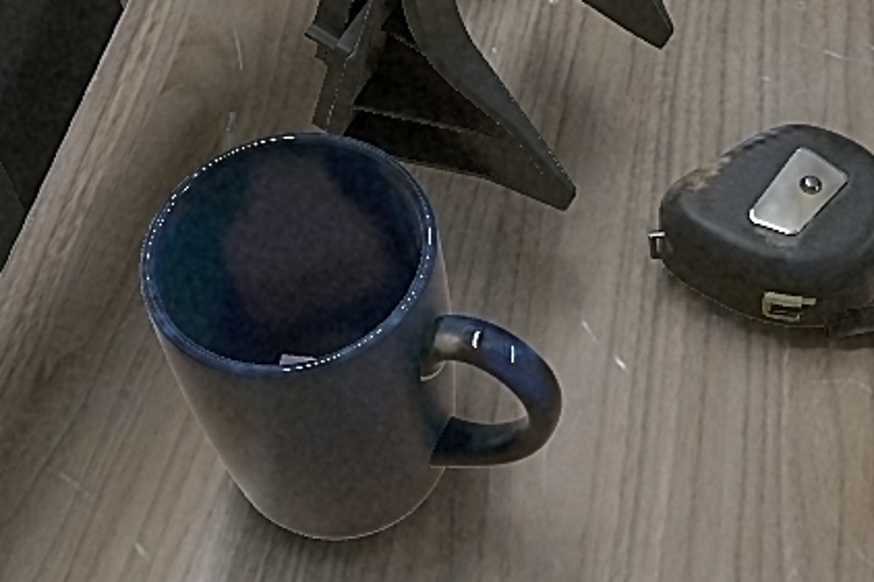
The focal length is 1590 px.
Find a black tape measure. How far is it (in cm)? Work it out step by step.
Position in the image: (823, 239)
Opposite edges: (782, 325), (869, 151)
Size in pixels = sqrt((869 - 782)^2 + (325 - 151)^2) = 195 px
Real size: about 6.3 cm
Depth = focal length * real size / size in pixels = 1590 * 6.3 / 195 = 51.4 cm
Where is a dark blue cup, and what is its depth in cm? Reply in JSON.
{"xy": [338, 440], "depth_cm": 43.1}
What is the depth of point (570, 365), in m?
0.521
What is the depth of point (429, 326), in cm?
42.8
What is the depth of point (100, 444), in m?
0.523
